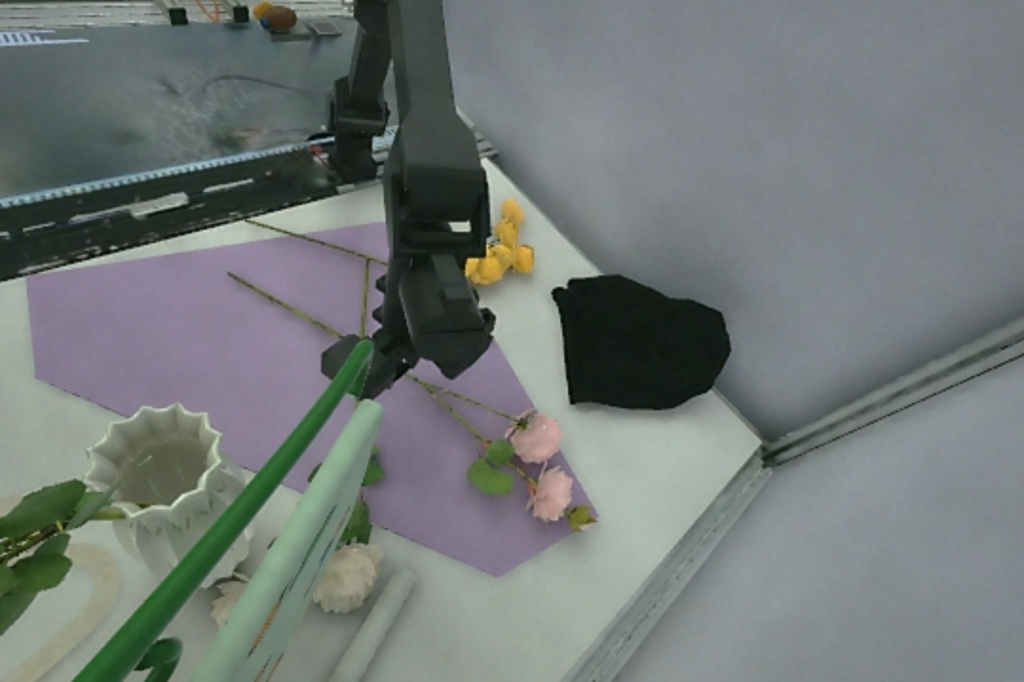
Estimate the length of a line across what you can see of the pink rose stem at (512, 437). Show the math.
Actual size: about 9.3 cm
Opposite edges: (488, 459), (543, 410)
Apparent size = sqrt((543 - 488)^2 + (459 - 410)^2) = 74 px
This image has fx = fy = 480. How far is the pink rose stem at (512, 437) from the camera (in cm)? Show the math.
Depth = focal length * actual size / apparent size = 480 * 9.3 / 74 = 60.3 cm
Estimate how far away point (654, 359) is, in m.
0.72
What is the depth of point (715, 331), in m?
0.72
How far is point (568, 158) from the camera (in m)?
0.86
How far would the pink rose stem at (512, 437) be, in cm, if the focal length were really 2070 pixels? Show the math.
Depth = focal length * actual size / apparent size = 2070 * 9.3 / 74 = 260.1 cm
